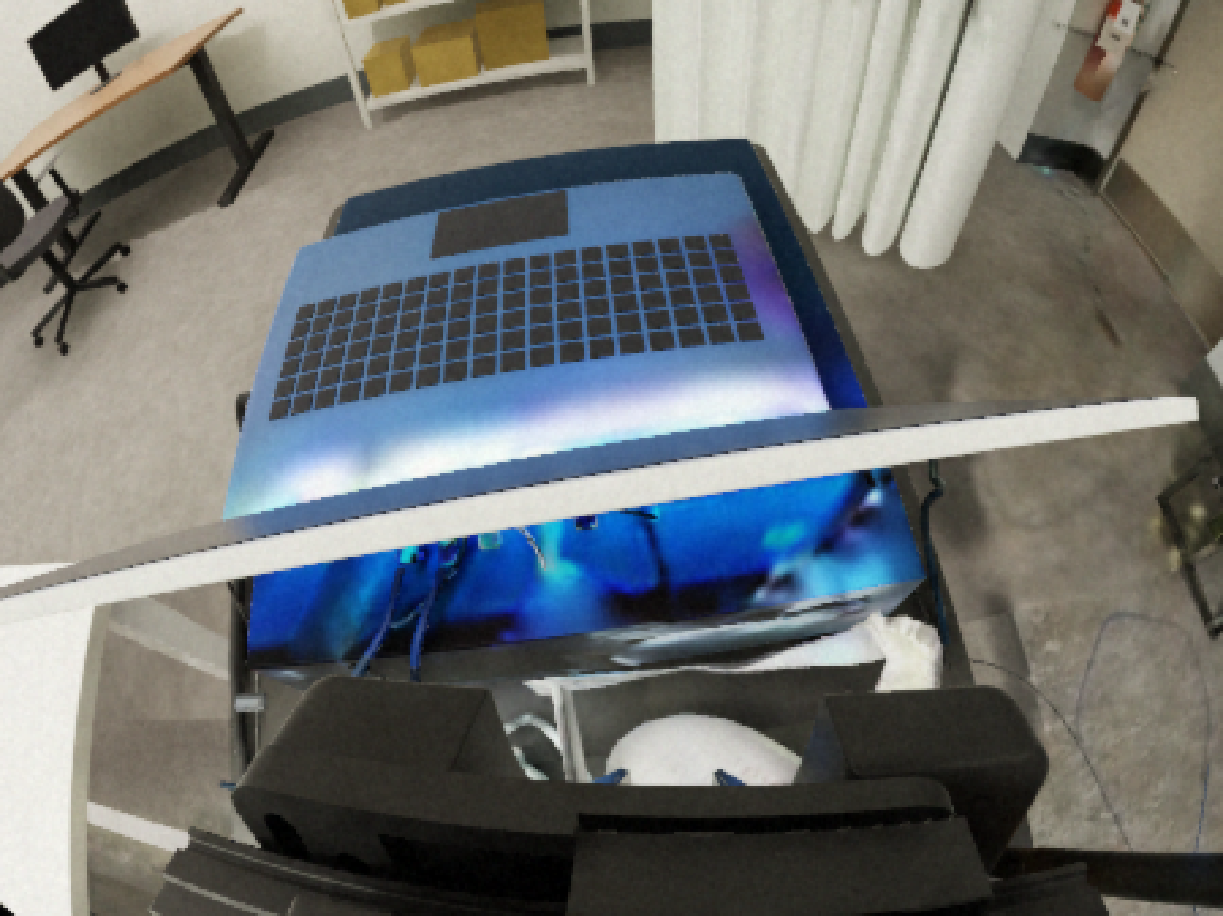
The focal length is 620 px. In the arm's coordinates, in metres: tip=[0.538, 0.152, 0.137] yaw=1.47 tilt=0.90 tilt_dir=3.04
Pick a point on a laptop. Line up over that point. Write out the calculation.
Laptop: pixel (574, 406)
Spot straight below the gripper: (672, 790)
Offset right in the image ~ -0.062 m
Offset up in the image ~ 0.211 m
Image right, in the arm's axes = (cos(yaw), sin(yaw)) = (cos(1.47), sin(1.47)) = (0.101, 0.995)
Image up, in the arm's axes = (-sin(yaw), cos(yaw)) = (-0.995, 0.101)
Move = offset right * image right + offset up * image up = -0.062 * (0.101, 0.995) + 0.211 * (-0.995, 0.101) = (-0.216, -0.040) m
New position = tip + move = (0.538, 0.152) + (-0.216, -0.040) = (0.322, 0.112) m
Distance to move = sqrt((-0.216)**2 + (-0.040)**2) = 0.220 m
Lined up to begin with (within 0.02 m)? 0.220 >= 0.02, so no
